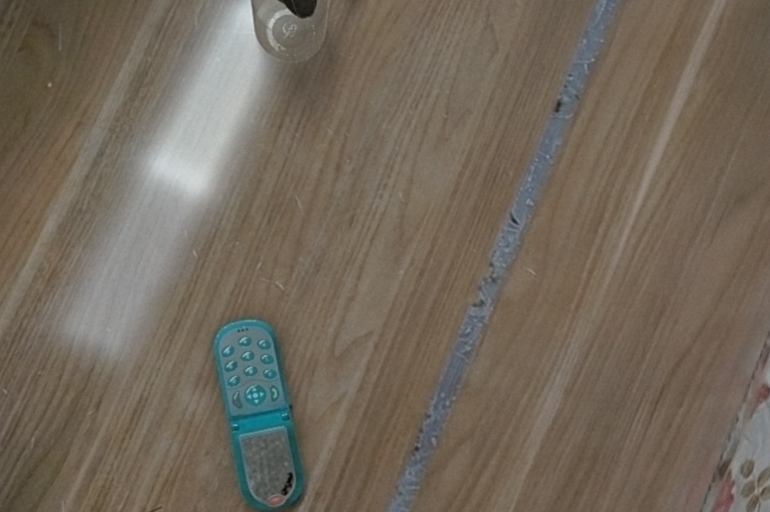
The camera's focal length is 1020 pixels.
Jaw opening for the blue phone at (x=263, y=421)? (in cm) 5.0
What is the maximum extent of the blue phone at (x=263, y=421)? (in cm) 16.0
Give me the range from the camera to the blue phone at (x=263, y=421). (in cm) 84.9
